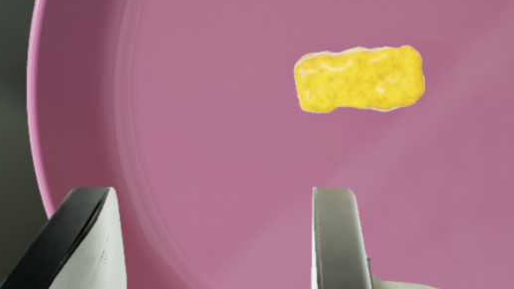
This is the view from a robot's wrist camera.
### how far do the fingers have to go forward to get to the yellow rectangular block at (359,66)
To be level with the yellow rectangular block at (359,66), the gripper must still advance 4.4 cm.

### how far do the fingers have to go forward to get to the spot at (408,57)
To be level with the spot at (408,57), the gripper must still advance 4.5 cm.

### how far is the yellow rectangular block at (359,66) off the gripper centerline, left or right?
Centering the tool tip on the yellow rectangular block at (359,66) calls for a sideways translation of 2.7 cm right.

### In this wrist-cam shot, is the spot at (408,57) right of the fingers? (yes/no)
Yes.

